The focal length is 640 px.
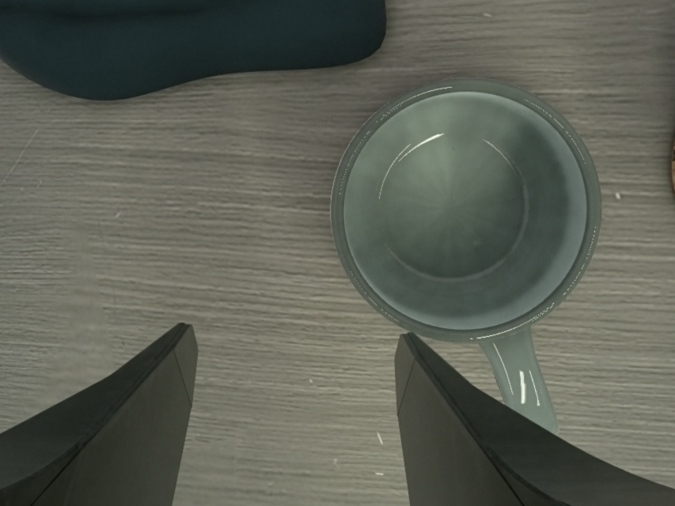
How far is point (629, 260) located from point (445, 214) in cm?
8.3

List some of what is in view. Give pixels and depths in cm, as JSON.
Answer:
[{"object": "grey-green cup", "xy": [521, 194], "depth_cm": 26.7}]

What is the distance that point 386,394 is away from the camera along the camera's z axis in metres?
0.297

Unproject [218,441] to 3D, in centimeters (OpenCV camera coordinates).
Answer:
(-5.8, 9.2, 31.0)

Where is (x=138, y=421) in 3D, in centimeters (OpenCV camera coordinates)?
(-3.2, 2.7, 10.2)

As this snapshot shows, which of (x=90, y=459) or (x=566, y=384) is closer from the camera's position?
(x=90, y=459)

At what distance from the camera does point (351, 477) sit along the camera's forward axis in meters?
0.303

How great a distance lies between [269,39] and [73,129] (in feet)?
0.357

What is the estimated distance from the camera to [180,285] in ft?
1.002

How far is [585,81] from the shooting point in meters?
0.274

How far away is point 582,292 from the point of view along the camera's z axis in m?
0.282

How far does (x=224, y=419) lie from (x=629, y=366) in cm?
18.7

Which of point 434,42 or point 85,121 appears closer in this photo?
point 434,42

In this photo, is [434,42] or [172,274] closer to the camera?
[434,42]

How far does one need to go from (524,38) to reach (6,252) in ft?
0.872

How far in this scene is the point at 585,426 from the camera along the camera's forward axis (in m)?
0.287

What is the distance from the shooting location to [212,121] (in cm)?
29.6

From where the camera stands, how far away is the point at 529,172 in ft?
0.865
